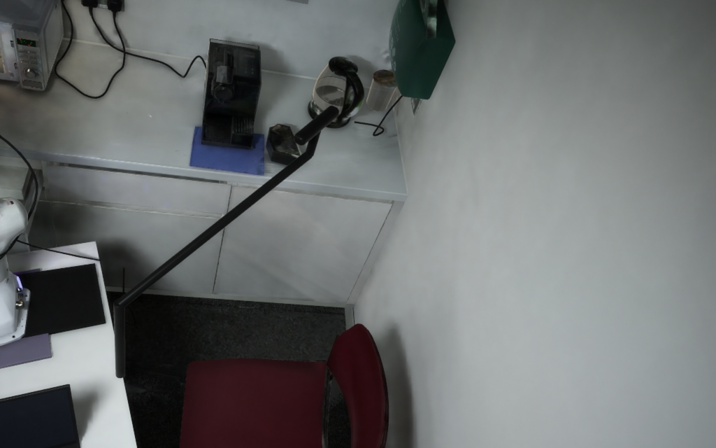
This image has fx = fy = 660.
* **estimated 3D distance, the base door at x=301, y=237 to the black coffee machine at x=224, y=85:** 0.69 meters
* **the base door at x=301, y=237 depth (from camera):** 2.55 meters
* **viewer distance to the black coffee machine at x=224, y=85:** 2.12 meters
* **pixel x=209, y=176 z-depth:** 2.24 meters
